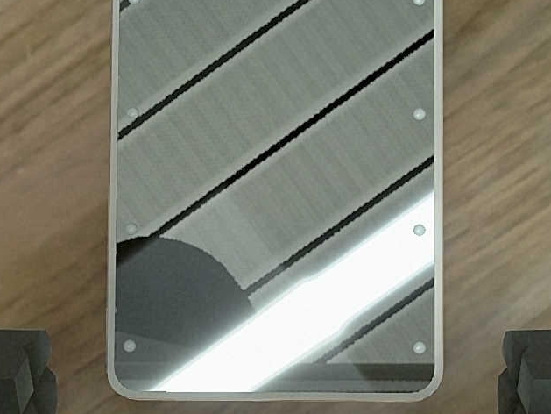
Which has the lower depth value, the surface at (61, 137) or the open compact mirror @ (330, 108)?
open compact mirror @ (330, 108)
Find how much deeper the surface at (481, 48) is than the surface at (272, 378) in this image. I need it in cm.
7.1
I'm trying to figure out how much farther back the surface at (457, 177) is than the surface at (37, 352). Any idea? I need it in cm.
8.5
What depth does the camera see the surface at (297, 327) at? I need it in cm.
15.3
Please tell me the depth of the surface at (174, 197) as seen from the camera. I need it in cm.
15.6
How far do you reckon the open compact mirror @ (330, 108) is from the surface at (272, 378)? I need it in cm.
5.1
